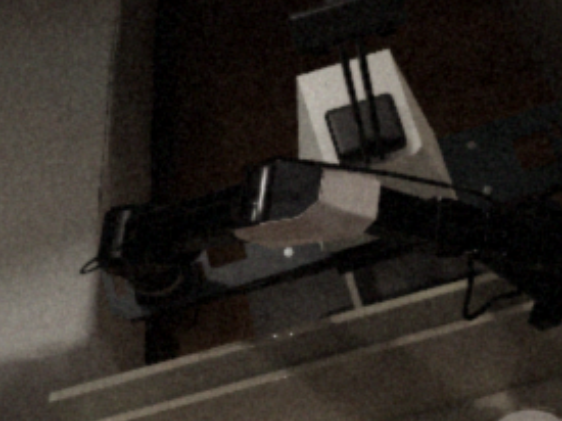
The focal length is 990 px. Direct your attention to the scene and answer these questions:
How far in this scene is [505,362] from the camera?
139.9cm

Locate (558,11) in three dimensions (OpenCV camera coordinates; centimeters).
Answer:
(68.1, -49.2, 241.8)

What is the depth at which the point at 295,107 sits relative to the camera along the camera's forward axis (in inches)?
120.00

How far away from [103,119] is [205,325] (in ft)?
1.73

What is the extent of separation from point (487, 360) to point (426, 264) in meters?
0.44

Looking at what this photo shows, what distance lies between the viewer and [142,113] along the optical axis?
107.83 inches

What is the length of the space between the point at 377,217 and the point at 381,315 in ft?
1.15

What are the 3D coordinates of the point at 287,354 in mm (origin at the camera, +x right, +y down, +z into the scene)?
(8, 199, 1377)

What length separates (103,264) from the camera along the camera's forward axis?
4.273ft

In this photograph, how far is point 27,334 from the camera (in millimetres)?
1821

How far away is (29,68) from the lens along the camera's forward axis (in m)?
2.69

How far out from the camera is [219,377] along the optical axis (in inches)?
54.73

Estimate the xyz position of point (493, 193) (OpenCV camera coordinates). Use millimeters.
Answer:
(305, -26, 1414)

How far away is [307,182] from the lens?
3.352 ft

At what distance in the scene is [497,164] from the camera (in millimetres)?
1427
